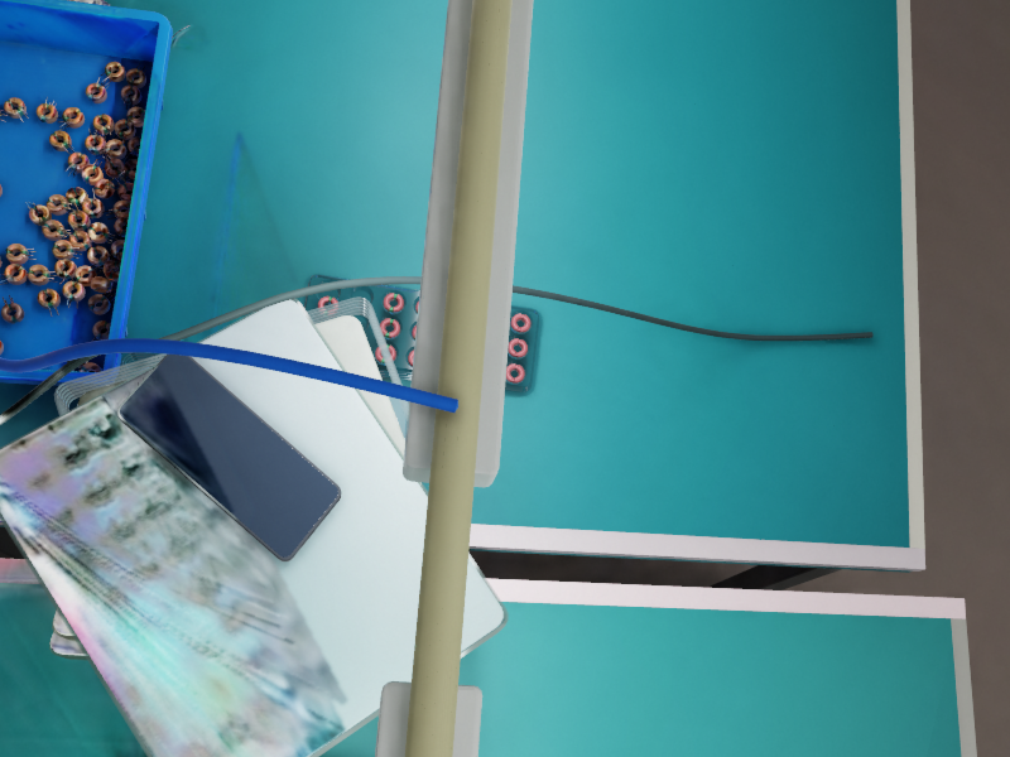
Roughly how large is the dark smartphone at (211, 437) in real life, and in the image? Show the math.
True size ~ 20.2 cm
Edges: (144, 378), (316, 529)
Size in the image = sqrt((316 - 144)**2 + (529 - 378)**2) = 229 px
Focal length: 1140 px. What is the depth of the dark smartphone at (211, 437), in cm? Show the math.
Depth = focal length * true size / size in the image = 1140 * 20.2 / 229 = 100.6 cm
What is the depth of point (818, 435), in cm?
140.4
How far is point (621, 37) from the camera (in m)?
1.484
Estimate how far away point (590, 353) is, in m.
1.368
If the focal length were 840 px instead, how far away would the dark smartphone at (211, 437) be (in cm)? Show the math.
Depth = focal length * true size / size in the image = 840 * 20.2 / 229 = 74.1 cm
